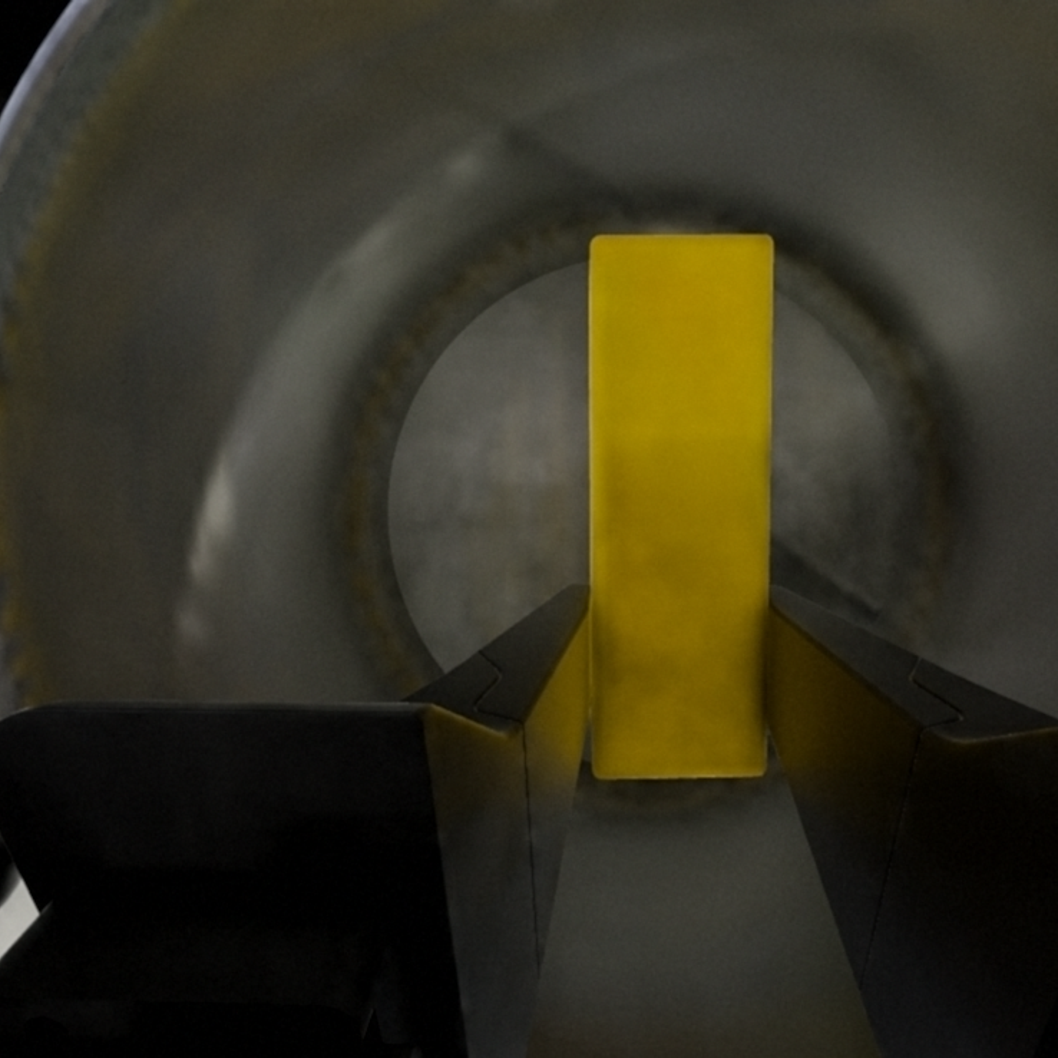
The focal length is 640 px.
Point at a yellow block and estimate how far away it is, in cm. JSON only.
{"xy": [665, 541], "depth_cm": 9.6}
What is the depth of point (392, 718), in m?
0.037
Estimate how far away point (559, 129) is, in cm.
13.7
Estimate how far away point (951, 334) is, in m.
0.149
